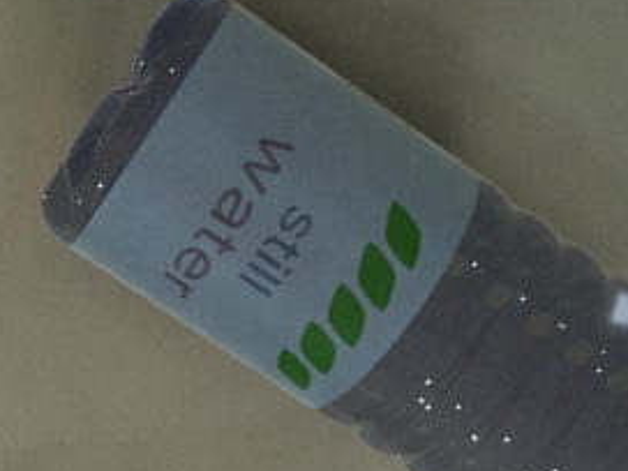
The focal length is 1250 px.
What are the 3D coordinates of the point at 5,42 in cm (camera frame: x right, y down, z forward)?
(-9.1, -5.7, 36.8)

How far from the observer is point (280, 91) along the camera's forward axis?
305mm

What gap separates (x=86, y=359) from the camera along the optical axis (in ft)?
1.362

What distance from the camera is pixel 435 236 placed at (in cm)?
30.9

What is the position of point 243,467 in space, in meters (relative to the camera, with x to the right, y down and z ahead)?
(-0.024, 0.080, 0.427)

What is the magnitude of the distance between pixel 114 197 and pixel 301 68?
57 millimetres

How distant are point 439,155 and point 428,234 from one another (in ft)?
0.090

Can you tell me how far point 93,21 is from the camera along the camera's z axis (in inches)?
14.23

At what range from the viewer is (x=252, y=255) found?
30.1cm

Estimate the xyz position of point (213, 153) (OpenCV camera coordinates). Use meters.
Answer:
(-0.024, -0.019, 0.296)

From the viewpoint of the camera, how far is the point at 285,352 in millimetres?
314

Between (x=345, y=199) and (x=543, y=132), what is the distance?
0.083 m

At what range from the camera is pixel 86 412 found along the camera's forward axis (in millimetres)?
425

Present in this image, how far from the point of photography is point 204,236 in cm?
30.0

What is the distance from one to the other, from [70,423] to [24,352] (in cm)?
3.2

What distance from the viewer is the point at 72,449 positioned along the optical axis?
0.434 metres
